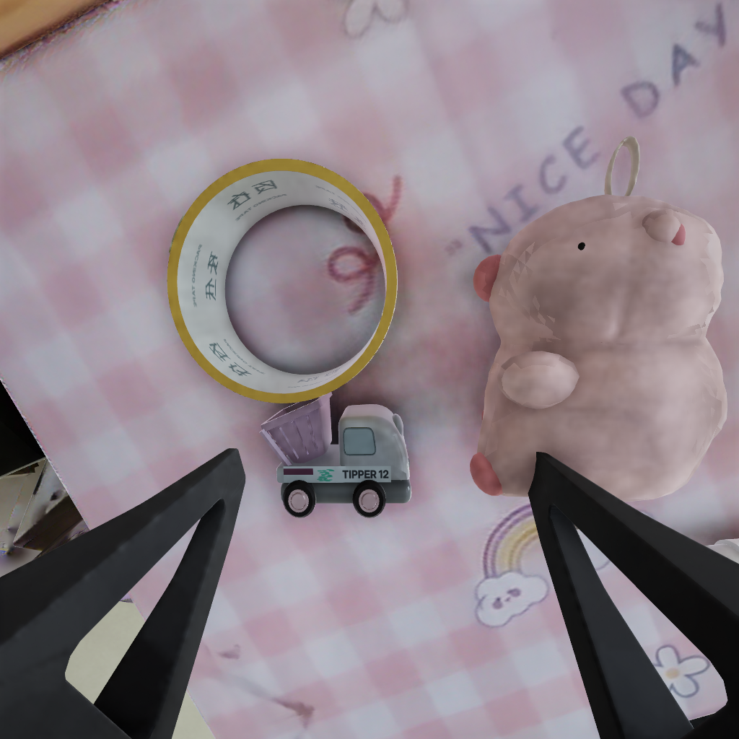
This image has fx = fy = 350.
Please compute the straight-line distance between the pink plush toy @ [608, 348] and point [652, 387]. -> 1.4 centimetres
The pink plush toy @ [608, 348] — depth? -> 9.6 centimetres
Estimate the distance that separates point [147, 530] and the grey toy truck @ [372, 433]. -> 8.4 centimetres
